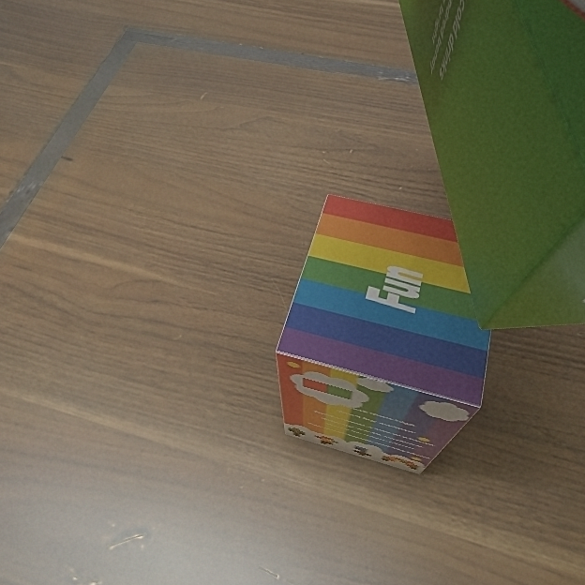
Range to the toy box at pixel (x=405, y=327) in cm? 23.0
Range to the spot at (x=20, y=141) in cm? 46.2
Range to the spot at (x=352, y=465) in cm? 32.9
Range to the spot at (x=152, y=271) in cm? 39.7
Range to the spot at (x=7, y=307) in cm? 38.5
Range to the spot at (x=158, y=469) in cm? 33.0
